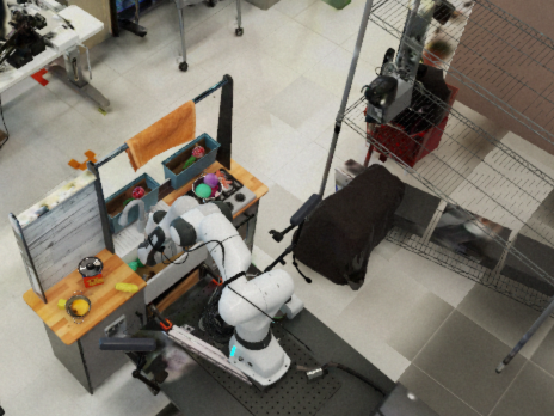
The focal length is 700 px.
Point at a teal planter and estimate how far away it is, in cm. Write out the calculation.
Position in the image: (180, 173)
Edge pixels: (182, 148), (200, 173)
Span in the image = √((200 - 182)² + (173 - 148)²) = 31 px
Real span ≈ 13.6 cm
Depth = focal length × real span / span in the image = 700 × 13.6 / 31 = 307.1 cm
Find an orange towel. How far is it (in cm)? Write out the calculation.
Position in the image: (164, 130)
Edge pixels: (129, 159), (195, 117)
Span in the image = √((195 - 129)² + (159 - 117)²) = 78 px
Real span ≈ 30.7 cm
Depth = focal length × real span / span in the image = 700 × 30.7 / 78 = 275.5 cm
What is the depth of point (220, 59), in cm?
446.3
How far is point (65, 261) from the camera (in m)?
2.721
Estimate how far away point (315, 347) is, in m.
2.503
